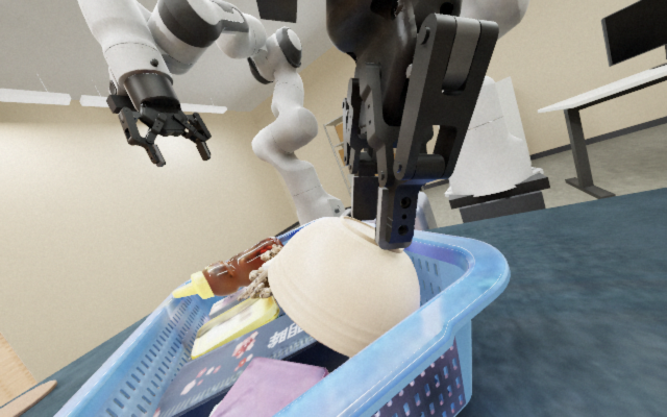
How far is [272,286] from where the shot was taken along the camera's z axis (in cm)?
13.4

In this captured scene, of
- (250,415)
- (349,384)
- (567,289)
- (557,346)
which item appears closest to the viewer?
(349,384)

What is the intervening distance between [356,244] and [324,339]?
0.053 m

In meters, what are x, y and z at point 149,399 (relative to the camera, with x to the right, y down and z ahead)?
(-0.143, 0.149, 0.167)

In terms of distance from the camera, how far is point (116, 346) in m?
0.481

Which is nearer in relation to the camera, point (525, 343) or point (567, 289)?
point (525, 343)

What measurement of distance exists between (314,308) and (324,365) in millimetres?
96

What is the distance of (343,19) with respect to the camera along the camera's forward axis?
11.2 cm

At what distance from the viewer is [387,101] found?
113 millimetres

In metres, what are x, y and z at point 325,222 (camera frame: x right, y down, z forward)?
(-0.006, 0.010, 0.152)

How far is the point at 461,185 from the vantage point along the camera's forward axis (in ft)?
1.618

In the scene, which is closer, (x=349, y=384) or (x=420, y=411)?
(x=349, y=384)

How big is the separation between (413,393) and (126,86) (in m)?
0.593

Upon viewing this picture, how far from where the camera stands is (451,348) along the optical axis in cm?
11.7

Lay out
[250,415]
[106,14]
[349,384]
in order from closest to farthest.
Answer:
[349,384] → [250,415] → [106,14]

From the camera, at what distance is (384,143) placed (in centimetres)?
11.3

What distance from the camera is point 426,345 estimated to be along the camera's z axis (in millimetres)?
79

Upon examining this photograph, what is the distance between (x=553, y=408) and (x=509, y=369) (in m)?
0.028

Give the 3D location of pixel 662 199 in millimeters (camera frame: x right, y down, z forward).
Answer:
(397, -11, 260)

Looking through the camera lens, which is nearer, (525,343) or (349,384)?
(349,384)

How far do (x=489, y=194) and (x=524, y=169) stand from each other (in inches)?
3.31

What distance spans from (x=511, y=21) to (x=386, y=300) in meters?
0.536

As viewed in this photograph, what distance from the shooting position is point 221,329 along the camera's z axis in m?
0.245
